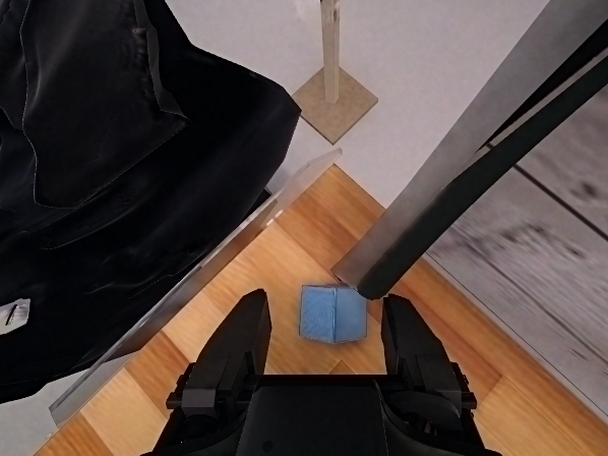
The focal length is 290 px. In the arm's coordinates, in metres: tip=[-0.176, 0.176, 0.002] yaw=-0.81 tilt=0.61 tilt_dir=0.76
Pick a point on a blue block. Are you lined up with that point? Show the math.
Blue block: pixel (342, 304)
Where the gripper would land if lowered vertically: (328, 308)
Gap right in the picture ≈ 0.008 m
Gap up in the picture ≈ 0.002 m
Picture right, in the arm's axes = (cos(yaw), sin(yaw)) = (cos(-0.81), sin(-0.81)) = (0.689, -0.724)
Picture up, in the arm's axes = (-sin(yaw), cos(yaw)) = (0.724, 0.689)
Move = gap right · picture right + gap up · picture up = 0.008 · (0.689, -0.724) + 0.002 · (0.724, 0.689) = (0.007, -0.004) m
Goal = tip + move = (-0.176, 0.176) + (0.007, -0.004) = (-0.169, 0.172) m
Distance to move = √(0.007² + (-0.004)²) = 0.008 m
Lined up (within 0.02 m)? 0.008 < 0.02, so yes
